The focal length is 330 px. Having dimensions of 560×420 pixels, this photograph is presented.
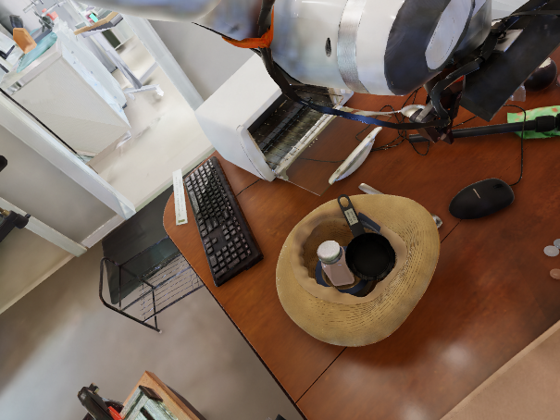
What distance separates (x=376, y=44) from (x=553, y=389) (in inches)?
19.84

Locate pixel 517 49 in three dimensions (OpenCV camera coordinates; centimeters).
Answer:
(23.3, -15.7, 34.0)

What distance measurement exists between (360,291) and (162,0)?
0.558 metres

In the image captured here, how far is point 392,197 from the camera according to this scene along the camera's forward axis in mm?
594

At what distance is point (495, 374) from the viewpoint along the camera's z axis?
0.485m

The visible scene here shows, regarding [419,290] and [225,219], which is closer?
[419,290]

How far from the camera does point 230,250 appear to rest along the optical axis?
807 millimetres

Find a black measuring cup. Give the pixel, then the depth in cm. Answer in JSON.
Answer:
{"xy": [380, 260], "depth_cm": 61.4}

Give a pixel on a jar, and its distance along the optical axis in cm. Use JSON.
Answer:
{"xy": [343, 273], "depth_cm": 61.5}

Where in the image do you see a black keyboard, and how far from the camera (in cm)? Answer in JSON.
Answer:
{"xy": [230, 248], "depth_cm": 81.5}

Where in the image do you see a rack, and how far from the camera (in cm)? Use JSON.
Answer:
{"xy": [161, 252], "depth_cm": 169.1}

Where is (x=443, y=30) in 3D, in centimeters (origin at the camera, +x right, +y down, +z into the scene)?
(12.8, -14.1, 27.0)

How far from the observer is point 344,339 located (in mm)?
510

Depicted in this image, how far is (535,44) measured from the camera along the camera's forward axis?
0.336 metres

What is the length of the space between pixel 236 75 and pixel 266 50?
670 millimetres

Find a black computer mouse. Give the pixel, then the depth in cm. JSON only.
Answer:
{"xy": [475, 204], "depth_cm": 62.0}

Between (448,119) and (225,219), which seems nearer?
(448,119)

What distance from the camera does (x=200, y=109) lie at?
896mm

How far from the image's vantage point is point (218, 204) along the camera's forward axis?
927 millimetres

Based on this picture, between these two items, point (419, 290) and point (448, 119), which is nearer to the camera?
point (448, 119)

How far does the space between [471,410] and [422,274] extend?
201 mm

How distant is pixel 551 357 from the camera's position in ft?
1.553
